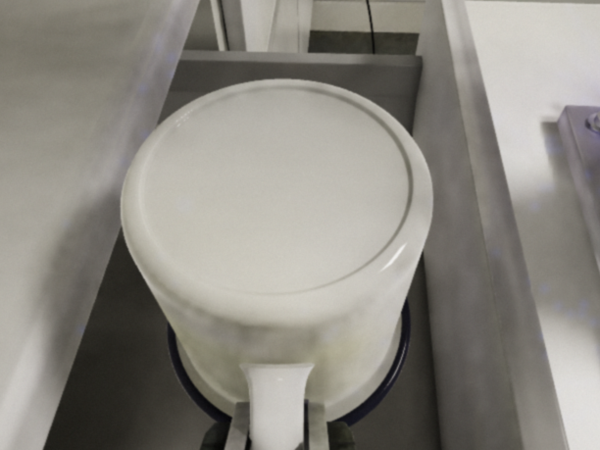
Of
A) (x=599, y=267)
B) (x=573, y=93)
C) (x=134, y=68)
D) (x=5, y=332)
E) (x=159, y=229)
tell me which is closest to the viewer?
(x=159, y=229)

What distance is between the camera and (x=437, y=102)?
360mm

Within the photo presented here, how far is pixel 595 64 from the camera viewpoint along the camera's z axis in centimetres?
44.8

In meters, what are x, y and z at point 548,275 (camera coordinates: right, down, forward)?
(0.164, 0.034, 0.325)

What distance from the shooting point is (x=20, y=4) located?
0.252m

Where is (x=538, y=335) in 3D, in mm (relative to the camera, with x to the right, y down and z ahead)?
(101, 47, 209)

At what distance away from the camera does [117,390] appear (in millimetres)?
331

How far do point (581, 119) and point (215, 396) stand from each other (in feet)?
1.166

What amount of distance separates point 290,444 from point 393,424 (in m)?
0.220

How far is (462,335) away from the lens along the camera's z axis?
0.885 ft

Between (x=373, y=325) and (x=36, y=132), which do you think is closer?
(x=373, y=325)

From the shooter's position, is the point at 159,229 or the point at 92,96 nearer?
the point at 159,229

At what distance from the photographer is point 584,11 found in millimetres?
496

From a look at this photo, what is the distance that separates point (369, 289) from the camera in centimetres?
10.6

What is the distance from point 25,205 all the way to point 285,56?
311mm

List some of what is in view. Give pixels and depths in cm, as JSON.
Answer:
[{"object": "white mug", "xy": [298, 189], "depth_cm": 12.2}]

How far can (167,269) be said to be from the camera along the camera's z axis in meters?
0.109

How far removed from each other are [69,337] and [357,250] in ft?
0.347
